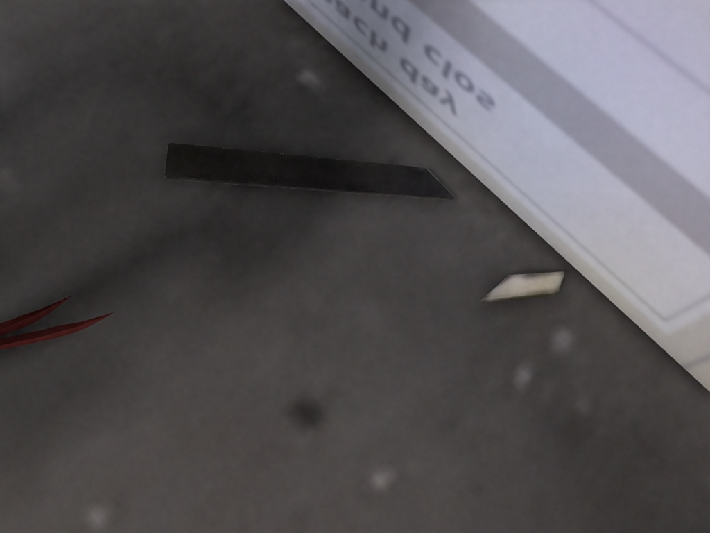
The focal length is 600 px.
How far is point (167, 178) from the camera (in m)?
0.214
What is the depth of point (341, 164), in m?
0.223
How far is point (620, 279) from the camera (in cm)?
20.3
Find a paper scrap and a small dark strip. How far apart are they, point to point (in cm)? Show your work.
Paper scrap: at (548, 282), depth ≈ 21.1 cm
Small dark strip: at (356, 173), depth ≈ 22.2 cm
Gap across the image ≈ 7.8 cm
Depth gap = 22.2 - 21.1 = 1.1 cm
Distance = sqrt(gap across the image^2 + depth gap^2) = sqrt(7.8^2 + 1.1^2) = 7.9 cm
